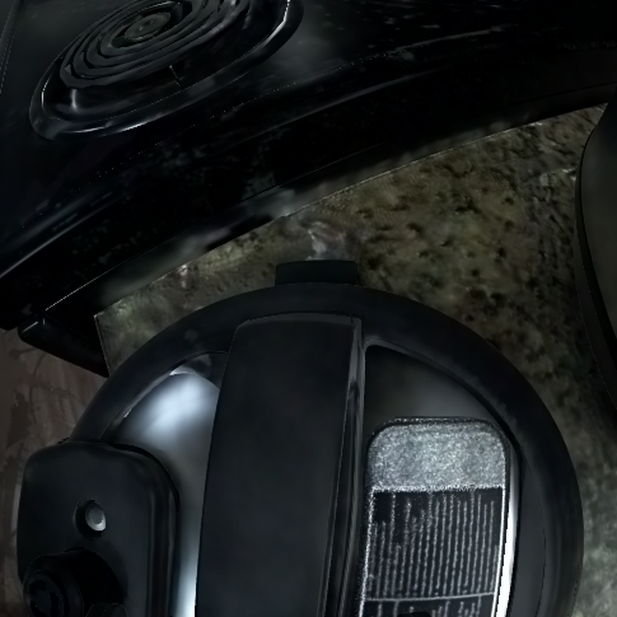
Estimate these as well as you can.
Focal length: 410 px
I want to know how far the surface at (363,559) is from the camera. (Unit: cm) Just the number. 10.7
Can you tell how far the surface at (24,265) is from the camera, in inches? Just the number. 6.4
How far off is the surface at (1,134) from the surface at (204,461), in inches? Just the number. 10.9
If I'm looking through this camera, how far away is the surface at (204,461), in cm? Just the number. 12.5
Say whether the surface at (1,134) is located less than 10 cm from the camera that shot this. nope
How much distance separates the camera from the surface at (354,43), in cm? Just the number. 19.2
